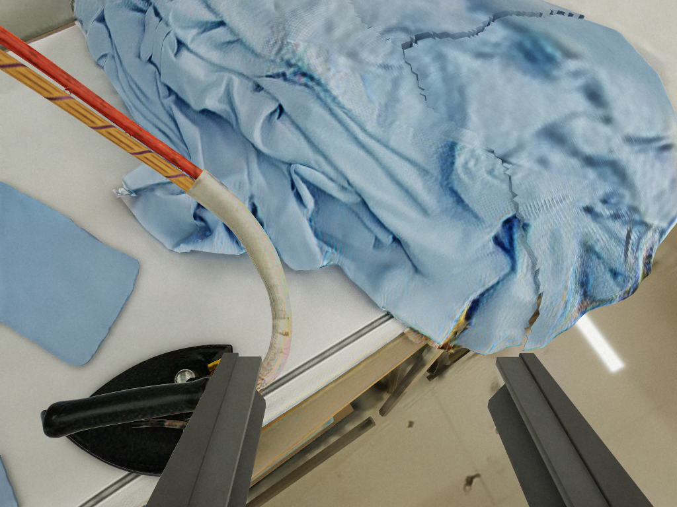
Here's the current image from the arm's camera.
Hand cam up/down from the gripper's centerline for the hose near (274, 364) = Down.
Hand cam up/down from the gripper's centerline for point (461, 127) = Up.
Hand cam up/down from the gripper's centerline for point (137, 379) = Down.
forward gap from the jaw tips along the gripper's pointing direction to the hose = 230 millimeters.
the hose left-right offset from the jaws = Left: 77 millimeters.
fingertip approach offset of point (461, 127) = 412 millimeters.
